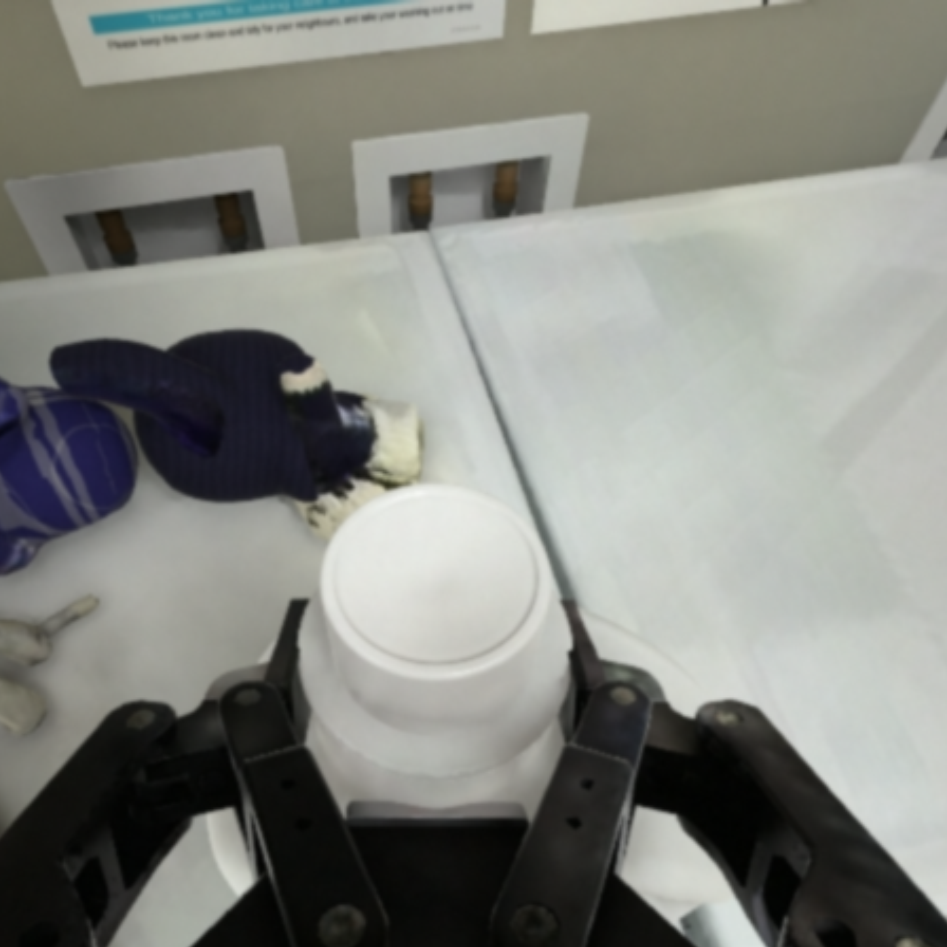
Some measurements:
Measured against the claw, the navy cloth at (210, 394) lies left.
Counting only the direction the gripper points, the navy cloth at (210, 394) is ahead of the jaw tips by 26.9 cm.
